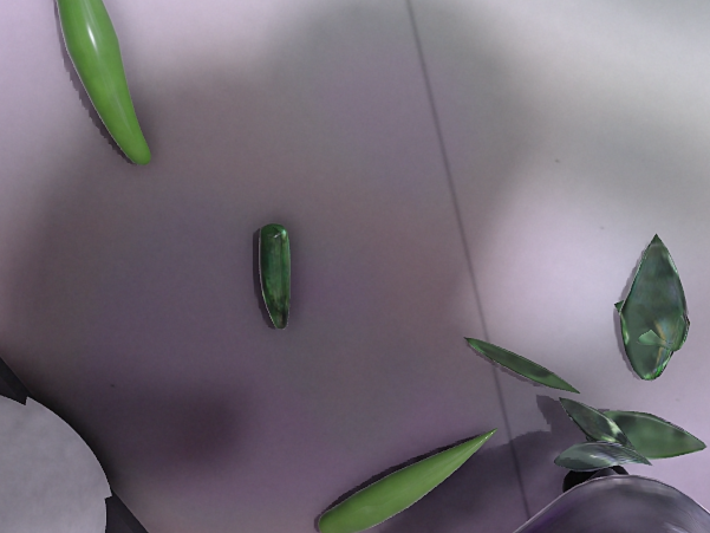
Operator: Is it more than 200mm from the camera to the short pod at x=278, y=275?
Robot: yes
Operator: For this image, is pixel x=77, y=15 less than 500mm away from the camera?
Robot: yes
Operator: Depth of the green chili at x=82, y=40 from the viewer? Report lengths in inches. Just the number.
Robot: 11.1
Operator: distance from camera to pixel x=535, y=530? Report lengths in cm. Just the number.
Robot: 28.6
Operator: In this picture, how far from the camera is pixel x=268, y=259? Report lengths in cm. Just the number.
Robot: 31.4
